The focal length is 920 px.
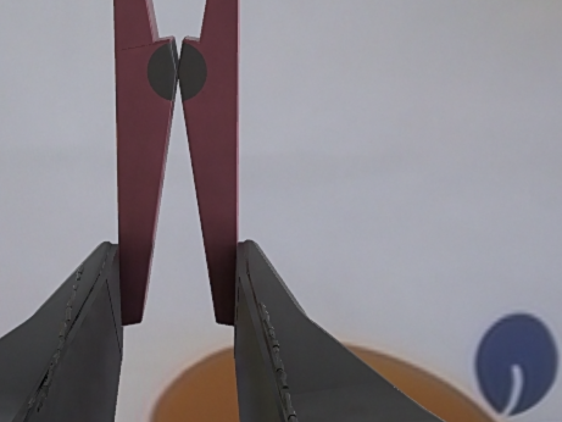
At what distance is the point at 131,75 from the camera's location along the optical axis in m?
0.135

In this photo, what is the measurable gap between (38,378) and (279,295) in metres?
0.036

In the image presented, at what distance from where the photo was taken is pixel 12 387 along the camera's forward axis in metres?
0.088

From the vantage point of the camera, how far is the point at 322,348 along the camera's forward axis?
0.326 feet

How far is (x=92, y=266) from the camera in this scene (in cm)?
12.9

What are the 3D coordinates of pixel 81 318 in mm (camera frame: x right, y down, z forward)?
(-24, 13, 109)

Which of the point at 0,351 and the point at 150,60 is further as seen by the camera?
the point at 150,60

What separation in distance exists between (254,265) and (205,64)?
0.031 meters

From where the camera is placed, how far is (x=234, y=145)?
0.139 meters

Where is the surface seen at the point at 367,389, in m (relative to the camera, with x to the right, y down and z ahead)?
(0.008, 0.017, 0.089)

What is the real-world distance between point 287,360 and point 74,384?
0.086 feet

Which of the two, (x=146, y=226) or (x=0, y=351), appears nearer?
(x=0, y=351)

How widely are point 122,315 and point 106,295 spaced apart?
0.019m

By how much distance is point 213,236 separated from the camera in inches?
5.59

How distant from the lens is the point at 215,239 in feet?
0.466

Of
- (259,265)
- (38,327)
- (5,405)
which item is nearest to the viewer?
(5,405)

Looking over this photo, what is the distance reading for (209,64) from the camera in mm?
136
